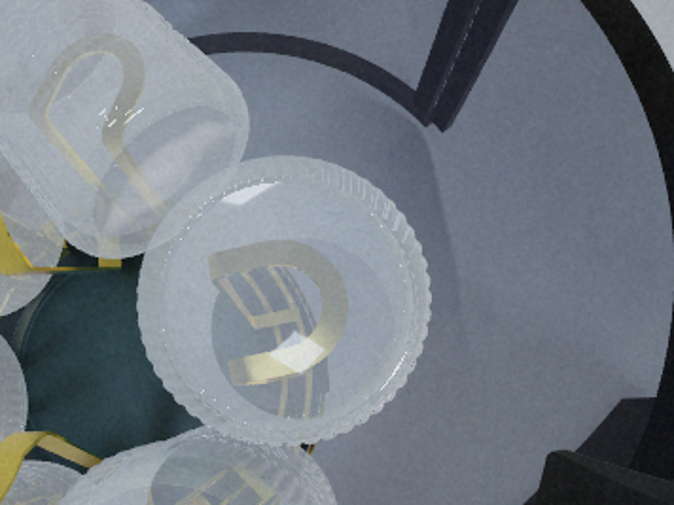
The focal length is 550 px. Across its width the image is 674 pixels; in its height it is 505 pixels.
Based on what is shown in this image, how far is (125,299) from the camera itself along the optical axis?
0.279 meters

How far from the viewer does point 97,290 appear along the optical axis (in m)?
0.279

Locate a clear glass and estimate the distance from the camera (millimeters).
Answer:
(258, 290), 125 millimeters

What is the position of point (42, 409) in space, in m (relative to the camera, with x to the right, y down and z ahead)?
(-0.159, 0.089, 0.260)

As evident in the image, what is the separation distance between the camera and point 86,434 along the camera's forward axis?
260 mm

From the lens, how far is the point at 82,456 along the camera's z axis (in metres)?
0.178

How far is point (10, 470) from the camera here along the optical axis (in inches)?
4.86

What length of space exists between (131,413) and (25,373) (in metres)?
0.066

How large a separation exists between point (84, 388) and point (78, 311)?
4.3 centimetres

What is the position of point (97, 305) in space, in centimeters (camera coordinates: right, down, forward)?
(-13.0, 3.1, 27.7)

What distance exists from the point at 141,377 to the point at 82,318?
0.046 m

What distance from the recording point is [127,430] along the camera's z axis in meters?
0.263

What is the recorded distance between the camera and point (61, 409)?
26.1 centimetres

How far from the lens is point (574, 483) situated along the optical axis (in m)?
0.067
